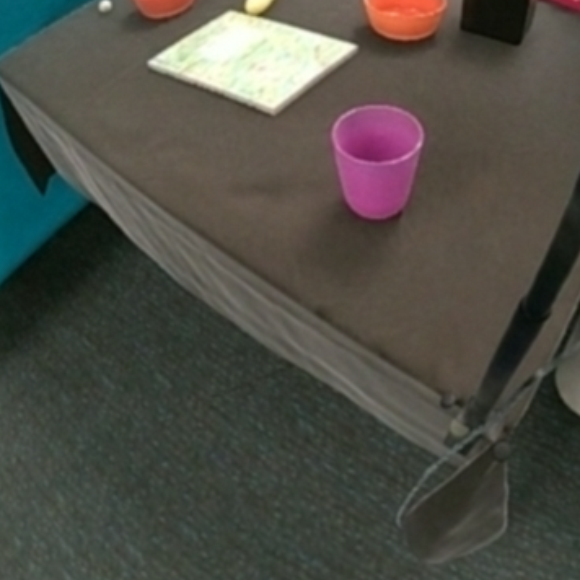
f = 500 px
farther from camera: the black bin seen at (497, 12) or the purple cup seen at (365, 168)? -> the black bin
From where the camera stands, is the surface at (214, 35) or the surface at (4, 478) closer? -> The surface at (214, 35) is the nearer one.
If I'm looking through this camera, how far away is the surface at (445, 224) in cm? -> Roughly 43.4 centimeters.
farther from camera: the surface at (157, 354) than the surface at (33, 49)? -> yes
